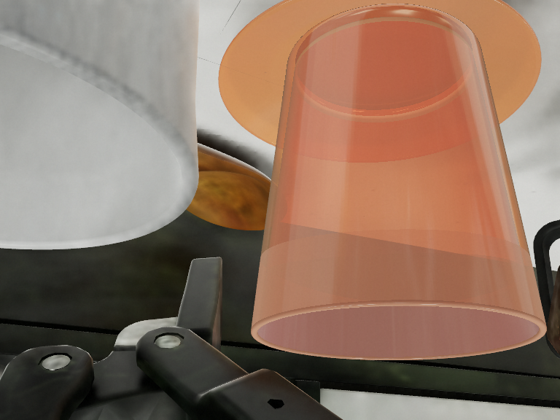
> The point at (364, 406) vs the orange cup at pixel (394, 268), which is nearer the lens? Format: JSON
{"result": "orange cup at pixel (394, 268)"}
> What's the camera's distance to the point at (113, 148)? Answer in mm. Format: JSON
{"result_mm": 124}
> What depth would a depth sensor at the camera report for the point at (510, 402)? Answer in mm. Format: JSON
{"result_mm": 358}
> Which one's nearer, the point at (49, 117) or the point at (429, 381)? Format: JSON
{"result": "point at (49, 117)"}
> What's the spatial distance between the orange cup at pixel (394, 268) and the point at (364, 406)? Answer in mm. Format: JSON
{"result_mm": 182}
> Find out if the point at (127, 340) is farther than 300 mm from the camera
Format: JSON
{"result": false}
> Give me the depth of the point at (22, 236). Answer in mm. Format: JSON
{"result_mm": 122}
